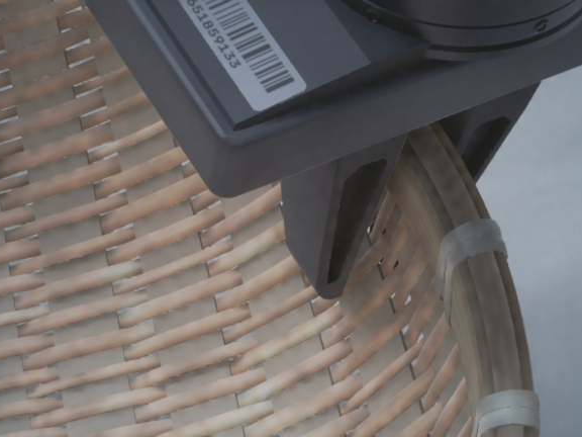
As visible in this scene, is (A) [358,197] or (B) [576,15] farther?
(A) [358,197]

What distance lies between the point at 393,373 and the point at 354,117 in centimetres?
9.4

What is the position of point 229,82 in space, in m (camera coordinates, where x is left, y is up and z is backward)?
(0.010, 0.022, -0.491)

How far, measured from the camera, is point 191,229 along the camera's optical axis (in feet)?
2.007

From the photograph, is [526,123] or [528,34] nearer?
[528,34]

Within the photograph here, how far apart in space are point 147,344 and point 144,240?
2.1 cm

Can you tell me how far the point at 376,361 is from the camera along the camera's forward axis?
58.4cm

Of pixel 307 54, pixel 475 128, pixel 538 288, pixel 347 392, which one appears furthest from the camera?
pixel 538 288

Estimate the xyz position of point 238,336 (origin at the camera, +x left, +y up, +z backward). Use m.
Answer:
(0.010, -0.023, -0.607)

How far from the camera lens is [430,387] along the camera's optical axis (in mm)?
569

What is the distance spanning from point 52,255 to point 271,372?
54mm

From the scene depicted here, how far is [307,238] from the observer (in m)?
0.567

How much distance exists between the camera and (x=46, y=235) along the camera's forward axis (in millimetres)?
624

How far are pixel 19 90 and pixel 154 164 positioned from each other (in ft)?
0.106

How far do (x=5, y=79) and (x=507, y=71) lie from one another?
0.473 feet

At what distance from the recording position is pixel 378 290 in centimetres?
58.2

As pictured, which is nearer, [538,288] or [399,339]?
[399,339]

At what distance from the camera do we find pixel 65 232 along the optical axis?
0.623 metres

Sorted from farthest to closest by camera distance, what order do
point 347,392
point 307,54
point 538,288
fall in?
point 538,288 → point 347,392 → point 307,54

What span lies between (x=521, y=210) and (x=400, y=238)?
0.408ft

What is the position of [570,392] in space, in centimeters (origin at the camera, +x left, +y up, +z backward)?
(-6.1, -3.8, -66.2)

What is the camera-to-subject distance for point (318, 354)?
23.42 inches

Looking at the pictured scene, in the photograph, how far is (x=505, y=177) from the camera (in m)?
0.698
